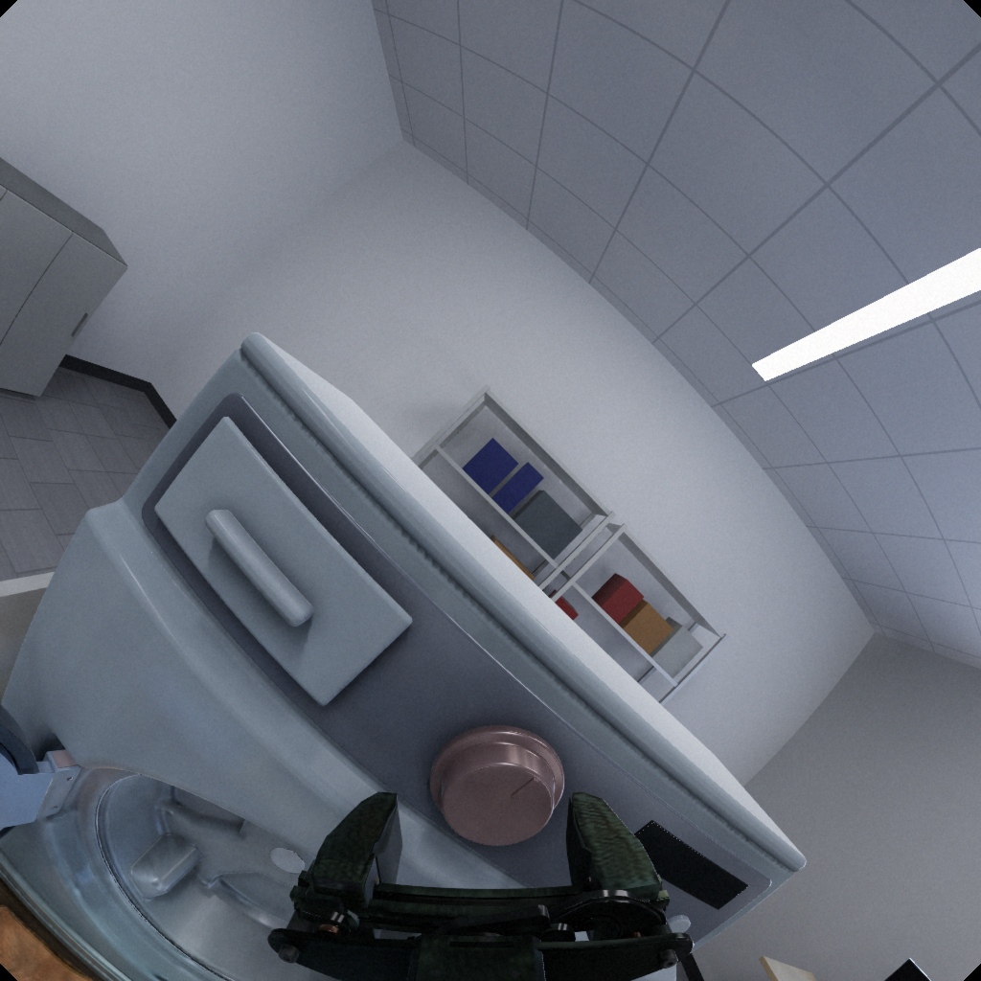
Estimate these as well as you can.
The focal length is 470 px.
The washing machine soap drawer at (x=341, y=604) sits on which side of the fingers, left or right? left
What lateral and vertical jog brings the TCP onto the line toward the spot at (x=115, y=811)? left: 24.7 centimeters; down: 10.0 centimeters
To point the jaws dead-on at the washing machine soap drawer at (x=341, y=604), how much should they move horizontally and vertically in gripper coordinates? left: 4.8 centimeters; up: 7.4 centimeters
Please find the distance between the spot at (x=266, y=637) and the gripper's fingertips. about 9.9 centimeters
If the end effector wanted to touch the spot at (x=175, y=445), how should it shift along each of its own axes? left: 12.3 centimeters; up: 13.0 centimeters; forward: 2.0 centimeters
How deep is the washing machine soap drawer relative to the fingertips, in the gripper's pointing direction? about 1.4 centimeters
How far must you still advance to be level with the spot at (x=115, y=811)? about 5.9 centimeters
